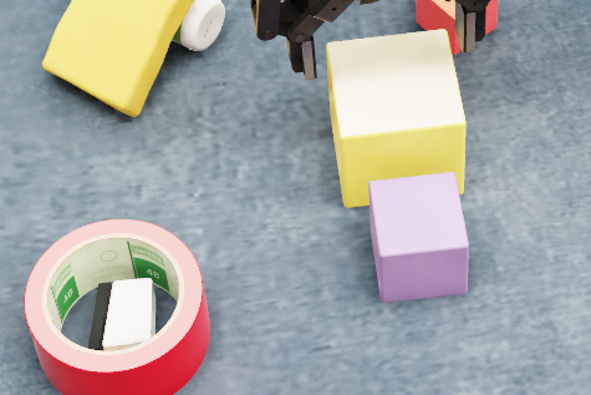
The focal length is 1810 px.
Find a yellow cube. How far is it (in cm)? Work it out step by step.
Position in the image: (386, 109)
Edges: (332, 126), (463, 110)
Size in the image = √((463 - 332)² + (126 - 110)²) = 132 px
Real size ≈ 7.7 cm
Depth = focal length · real size / size in the image = 1810 · 7.7 / 132 = 105.6 cm
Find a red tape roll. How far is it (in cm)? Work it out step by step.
Position in the image: (163, 366)
Edges: (33, 342), (203, 288)
Size in the image = √((203 - 33)² + (342 - 288)²) = 178 px
Real size ≈ 9.9 cm
Depth = focal length · real size / size in the image = 1810 · 9.9 / 178 = 100.7 cm
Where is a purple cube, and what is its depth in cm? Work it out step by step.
Position in the image: (429, 249)
Edges: (412, 177), (426, 299)
Size in the image = √((426 - 412)² + (299 - 177)²) = 123 px
Real size ≈ 7.1 cm
Depth = focal length · real size / size in the image = 1810 · 7.1 / 123 = 104.5 cm
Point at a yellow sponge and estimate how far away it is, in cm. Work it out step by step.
Position in the image: (127, 51)
Edges: (72, 0), (167, 47)
Size in the image = √((167 - 72)² + (47 - 0)²) = 106 px
Real size ≈ 7.0 cm
Depth = focal length · real size / size in the image = 1810 · 7.0 / 106 = 119.5 cm
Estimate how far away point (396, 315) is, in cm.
104.1
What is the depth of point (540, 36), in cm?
115.7
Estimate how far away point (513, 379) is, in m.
1.008
